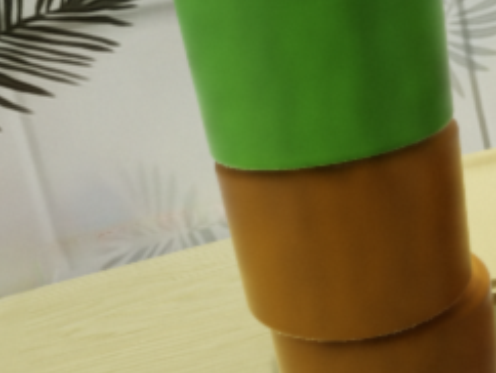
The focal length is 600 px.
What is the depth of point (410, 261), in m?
0.12
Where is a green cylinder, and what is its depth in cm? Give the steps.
Position in the image: (349, 87)
Opposite edges: (193, 79), (446, 33)
Span in pixels = sqrt((446 - 193)**2 + (79 - 33)**2) = 257 px
Actual span ~ 4.9 cm
Depth = focal length * actual span / span in pixels = 600 * 4.9 / 257 = 11.4 cm
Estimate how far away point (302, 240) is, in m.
0.12
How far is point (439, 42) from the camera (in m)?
0.12
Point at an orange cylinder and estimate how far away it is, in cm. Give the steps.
Position in the image: (316, 285)
Opposite edges: (235, 260), (466, 218)
Span in pixels = sqrt((466 - 235)**2 + (260 - 218)**2) = 235 px
Actual span ~ 4.9 cm
Depth = focal length * actual span / span in pixels = 600 * 4.9 / 235 = 12.5 cm
